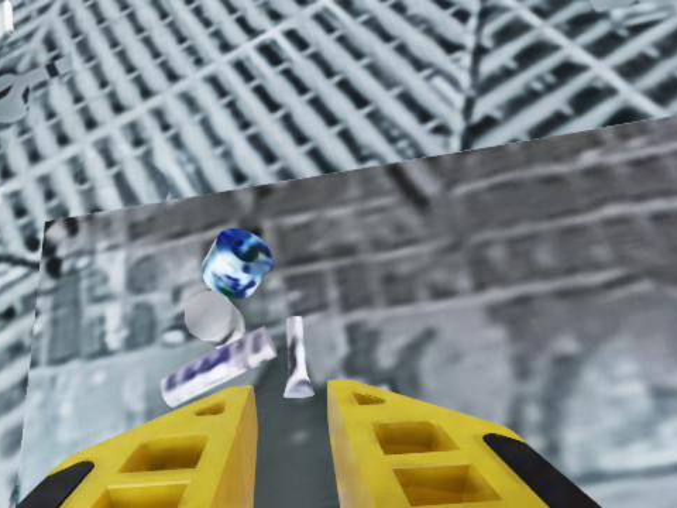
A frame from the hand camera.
- the surface at column 542, row 157 depth from viewpoint: 14.0 centimetres
- the bolt at column 295, row 345 camera depth: 11.6 centimetres
- camera depth of the short gray cylinder at column 202, row 311: 11.0 centimetres
- camera depth of the short blue hollow cylinder at column 224, row 261: 11.0 centimetres
- range to the surface at column 633, row 292: 12.2 centimetres
- est. distance the short blue hollow cylinder at column 224, row 261 to the short gray cylinder at column 202, row 311: 1.5 centimetres
- lens-to-surface at column 667, row 306 distance: 12.0 centimetres
